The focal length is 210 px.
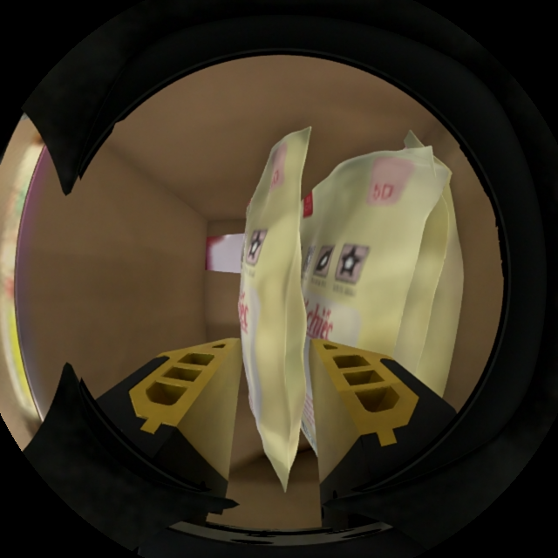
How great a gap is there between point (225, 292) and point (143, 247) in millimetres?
120

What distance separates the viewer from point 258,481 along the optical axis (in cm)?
9.3

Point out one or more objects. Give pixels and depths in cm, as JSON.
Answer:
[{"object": "yellow plastic bag", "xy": [282, 391], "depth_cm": 8.3}]

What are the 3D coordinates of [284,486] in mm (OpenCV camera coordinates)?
(3, 125, 85)

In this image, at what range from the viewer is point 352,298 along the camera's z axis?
92 mm

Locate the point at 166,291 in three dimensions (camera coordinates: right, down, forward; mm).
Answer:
(-88, 10, 153)

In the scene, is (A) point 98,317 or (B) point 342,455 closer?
(B) point 342,455

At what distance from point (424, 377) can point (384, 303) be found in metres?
0.042

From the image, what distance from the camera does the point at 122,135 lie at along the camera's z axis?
2.78 inches

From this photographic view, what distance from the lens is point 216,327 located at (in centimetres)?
23.1

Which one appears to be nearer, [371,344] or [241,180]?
[371,344]

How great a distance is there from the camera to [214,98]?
63 mm

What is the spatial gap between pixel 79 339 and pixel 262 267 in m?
0.095

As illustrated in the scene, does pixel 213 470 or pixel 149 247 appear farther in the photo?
pixel 149 247

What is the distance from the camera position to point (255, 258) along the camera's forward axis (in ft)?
0.313

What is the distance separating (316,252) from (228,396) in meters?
0.097

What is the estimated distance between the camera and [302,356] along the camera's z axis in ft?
0.319

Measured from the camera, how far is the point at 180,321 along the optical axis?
0.570 feet
